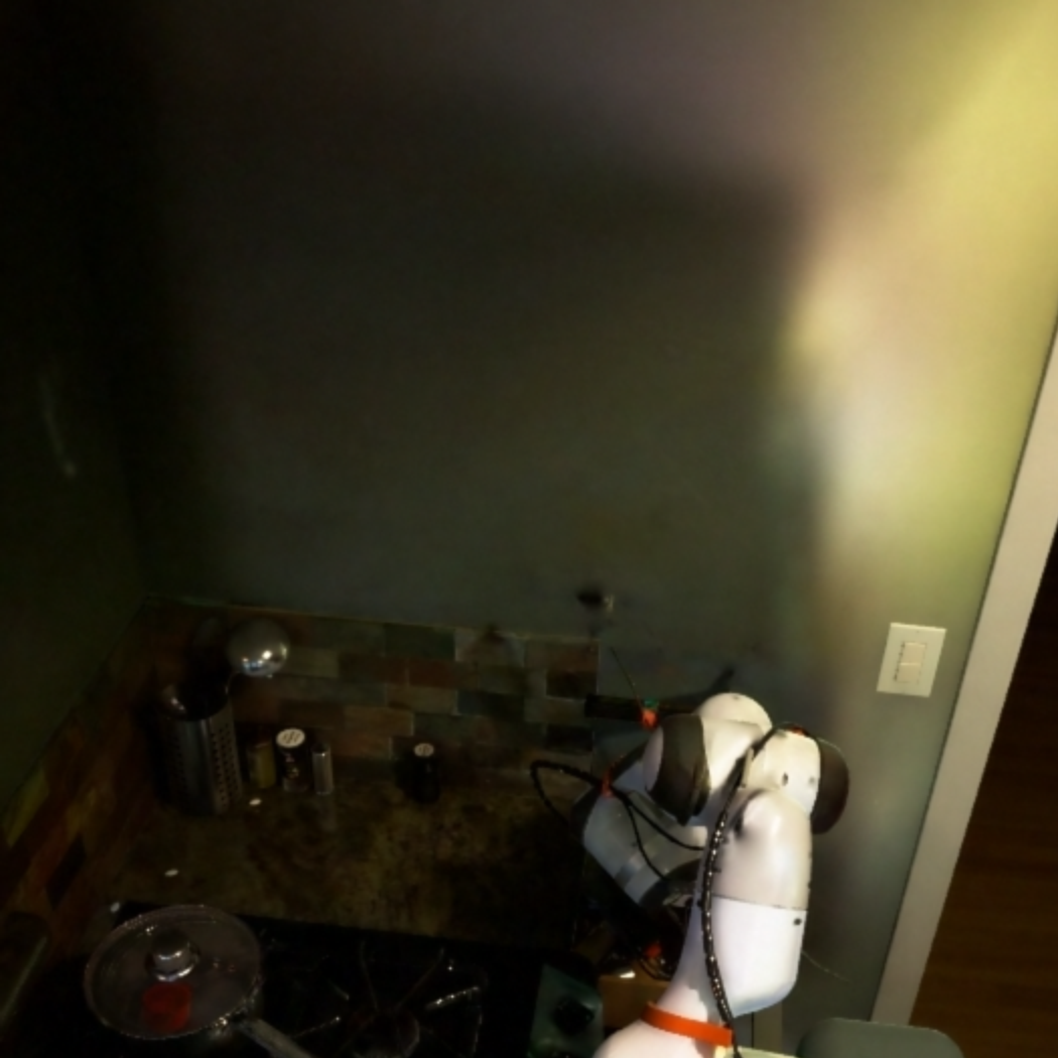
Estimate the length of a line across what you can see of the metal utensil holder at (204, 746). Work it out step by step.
Physical size ≈ 20.1 cm
Opposite edges: (188, 679), (211, 816)
Apparent size = √((211 − 188)² + (816 − 679)²) = 139 px
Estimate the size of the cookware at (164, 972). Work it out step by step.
Physical size ≈ 19.3 cm
Opposite edges: (84, 972), (261, 972)
Apparent size = 261 − 84 = 177 px
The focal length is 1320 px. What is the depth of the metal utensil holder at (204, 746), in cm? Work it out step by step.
Distance = focal length × physical size ÷ apparent size = 1320 × 20.1 ÷ 139 = 190.9 cm
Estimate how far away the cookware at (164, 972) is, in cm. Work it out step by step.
Distance = focal length × physical size ÷ apparent size = 1320 × 19.3 ÷ 177 = 143.9 cm
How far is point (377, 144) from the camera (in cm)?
146.4
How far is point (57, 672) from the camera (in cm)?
161.0
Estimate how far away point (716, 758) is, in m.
1.318
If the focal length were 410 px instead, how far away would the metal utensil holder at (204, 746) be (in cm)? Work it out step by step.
Distance = focal length × physical size ÷ apparent size = 410 × 20.1 ÷ 139 = 59.3 cm
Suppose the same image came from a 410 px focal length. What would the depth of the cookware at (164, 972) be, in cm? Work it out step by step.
Distance = focal length × physical size ÷ apparent size = 410 × 19.3 ÷ 177 = 44.7 cm
